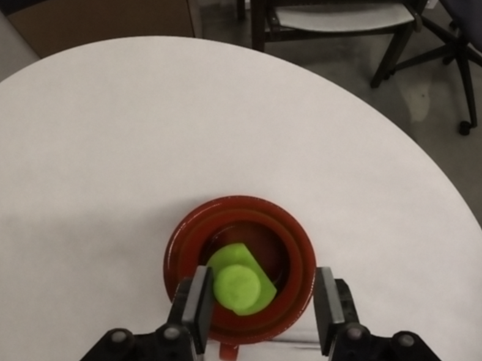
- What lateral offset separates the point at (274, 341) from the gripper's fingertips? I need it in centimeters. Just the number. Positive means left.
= -1.1
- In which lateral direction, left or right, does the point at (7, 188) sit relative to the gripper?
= left
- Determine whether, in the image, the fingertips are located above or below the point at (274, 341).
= above
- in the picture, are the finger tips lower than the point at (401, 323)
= no
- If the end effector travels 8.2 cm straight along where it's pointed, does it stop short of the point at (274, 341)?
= no
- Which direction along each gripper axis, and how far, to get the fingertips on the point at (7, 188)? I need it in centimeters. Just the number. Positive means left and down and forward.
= [28.8, 1.7, 12.1]
